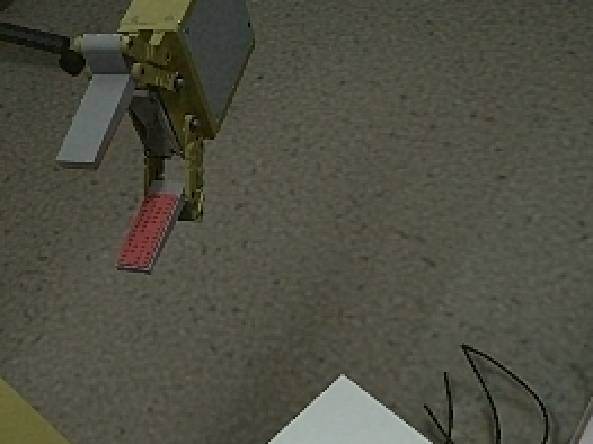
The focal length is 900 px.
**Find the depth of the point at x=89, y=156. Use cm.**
46

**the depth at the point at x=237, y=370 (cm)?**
145

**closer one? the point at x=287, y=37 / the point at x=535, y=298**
point at x=535, y=298

